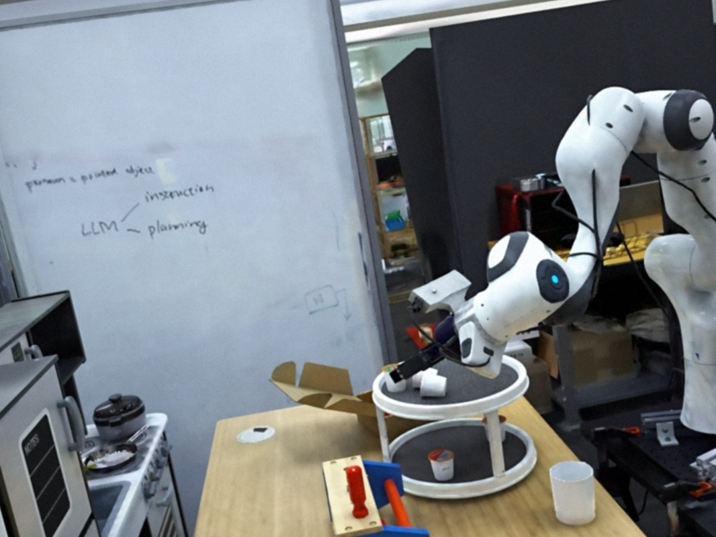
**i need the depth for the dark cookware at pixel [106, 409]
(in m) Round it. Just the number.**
1.9

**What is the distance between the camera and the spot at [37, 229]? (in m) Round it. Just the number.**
2.2

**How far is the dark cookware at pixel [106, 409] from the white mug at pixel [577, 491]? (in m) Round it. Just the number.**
1.2

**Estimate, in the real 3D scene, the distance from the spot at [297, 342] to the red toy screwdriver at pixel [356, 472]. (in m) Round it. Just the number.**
1.3

